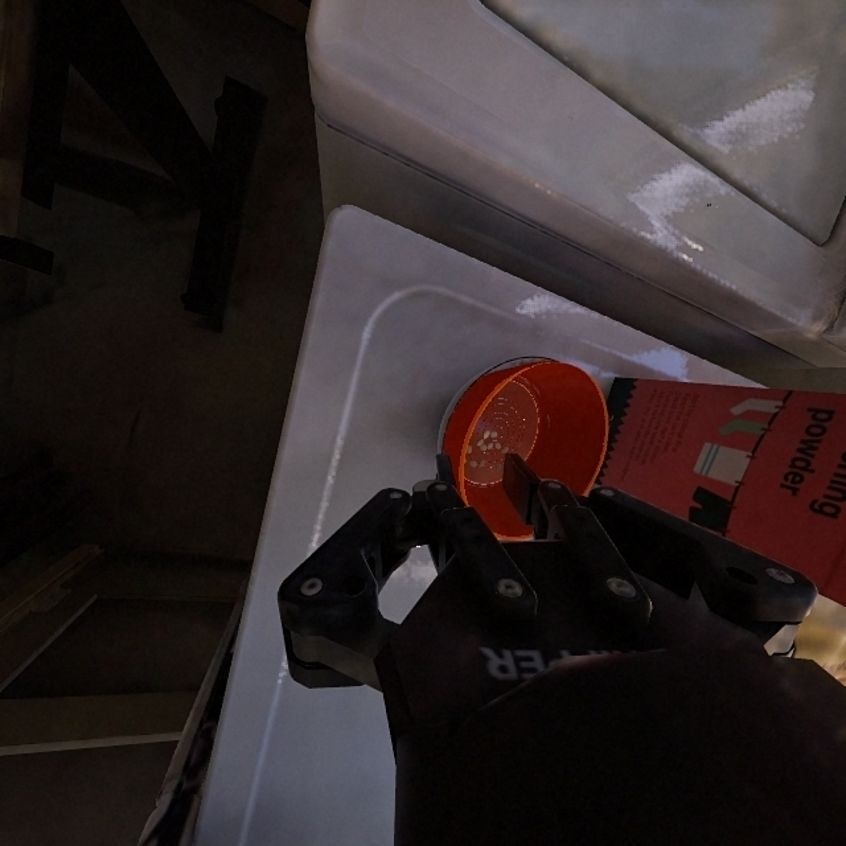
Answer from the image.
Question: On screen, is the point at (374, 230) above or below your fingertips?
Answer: above

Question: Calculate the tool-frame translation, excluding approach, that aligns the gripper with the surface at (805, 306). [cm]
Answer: right by 38.9 centimeters / up by 10.2 centimeters

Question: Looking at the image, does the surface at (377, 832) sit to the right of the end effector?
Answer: no

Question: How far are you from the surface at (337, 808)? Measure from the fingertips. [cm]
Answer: 38.1 centimeters

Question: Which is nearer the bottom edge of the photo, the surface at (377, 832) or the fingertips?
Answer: the surface at (377, 832)

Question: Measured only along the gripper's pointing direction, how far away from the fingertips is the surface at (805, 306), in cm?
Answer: 18.5 centimeters

